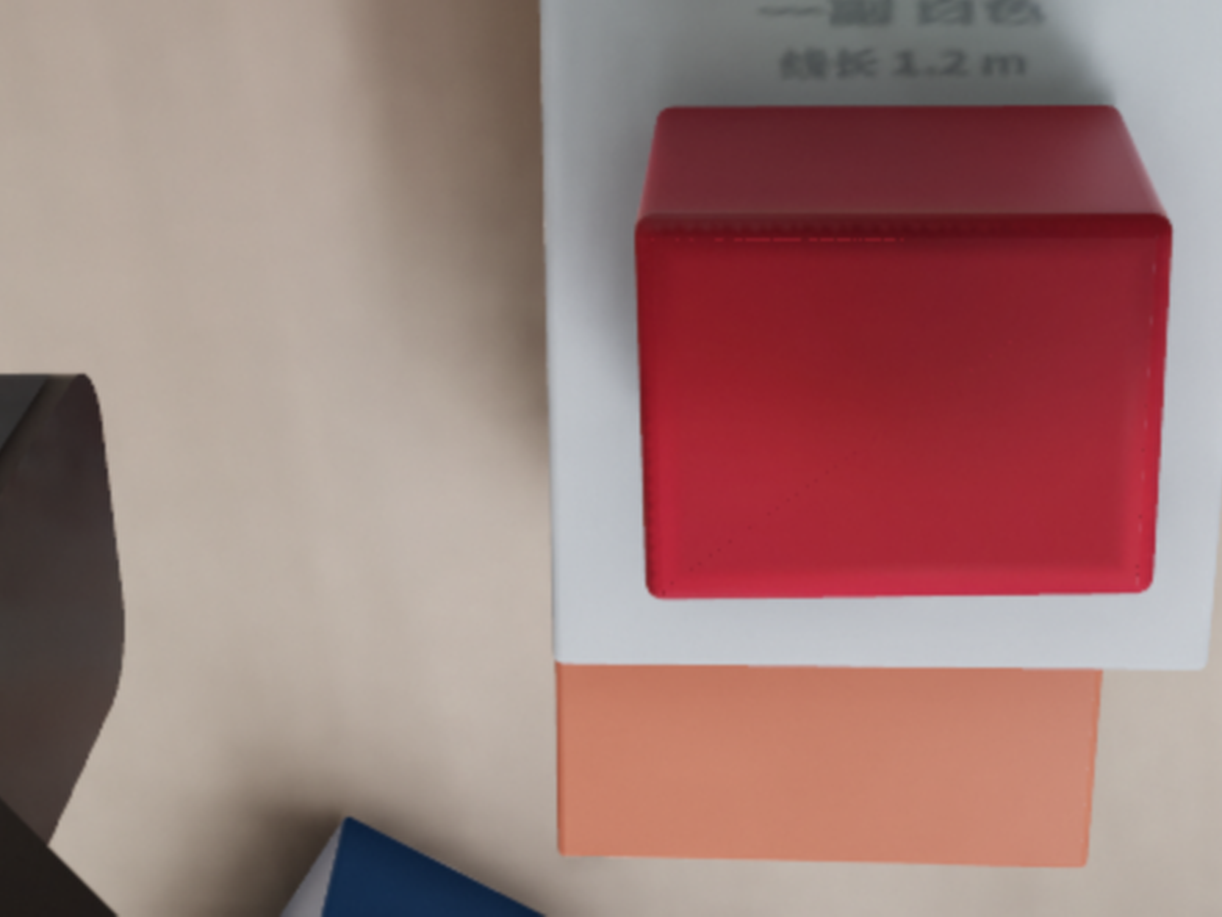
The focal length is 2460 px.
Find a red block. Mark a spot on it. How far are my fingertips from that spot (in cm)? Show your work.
Where the fingertips would meet: pixel (796, 466), depth ≈ 15.7 cm
Red block: pixel (973, 386), depth ≈ 18.0 cm
Ahead = object depth − fingertip depth = 18.0 − 15.7 = 2.3 cm
Right of the fingertips ≈ 1.4 cm
Down from the fingertips ≈ -0.4 cm
Straight-line distance = √(ahead² + right² + down²) = √(2.3² + 1.4² + (-0.4)²) = 2.7 cm
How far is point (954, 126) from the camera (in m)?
0.198
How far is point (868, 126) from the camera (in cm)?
19.8
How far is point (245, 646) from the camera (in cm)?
35.7
